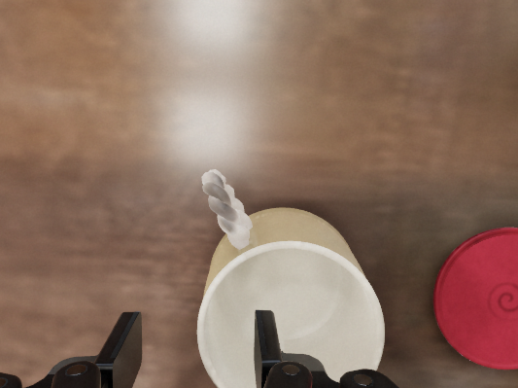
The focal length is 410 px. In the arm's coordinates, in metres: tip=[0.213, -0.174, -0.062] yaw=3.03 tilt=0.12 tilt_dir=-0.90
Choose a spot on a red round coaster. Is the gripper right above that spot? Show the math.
Red round coaster: pixel (489, 280)
Spot straight below the gripper: (204, 319)
Offset right in the image ≈ 0.162 m
Offset up in the image ≈ -0.001 m
Image right, in the arm's axes = (cos(yaw), sin(yaw)) = (cos(3.03), sin(3.03)) = (-0.994, 0.111)
Image up, in the arm's axes = (-sin(yaw), cos(yaw)) = (-0.111, -0.994)
Move = offset right × image right + offset up × image up = 0.162 × (-0.994, 0.111) + (-0.001) × (-0.111, -0.994) = (-0.161, 0.019) m
Target = tip + move = (0.213, -0.174) + (-0.161, 0.019) = (0.052, -0.155) m
Distance to move = √((-0.161)² + 0.019²) = 0.162 m
Lined up (within 0.02 m)? 0.162 ≥ 0.02, so no
